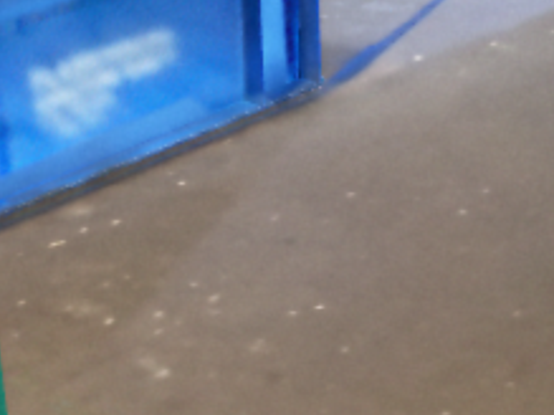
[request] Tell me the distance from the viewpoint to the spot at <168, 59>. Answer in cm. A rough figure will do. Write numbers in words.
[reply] One hundred forty-three centimetres.
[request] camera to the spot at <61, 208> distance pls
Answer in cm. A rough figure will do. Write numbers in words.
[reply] One hundred thirty-six centimetres.
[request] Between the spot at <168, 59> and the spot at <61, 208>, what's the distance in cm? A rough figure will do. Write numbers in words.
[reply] Fourteen centimetres.
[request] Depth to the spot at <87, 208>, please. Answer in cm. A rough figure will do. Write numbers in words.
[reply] One hundred thirty-six centimetres.
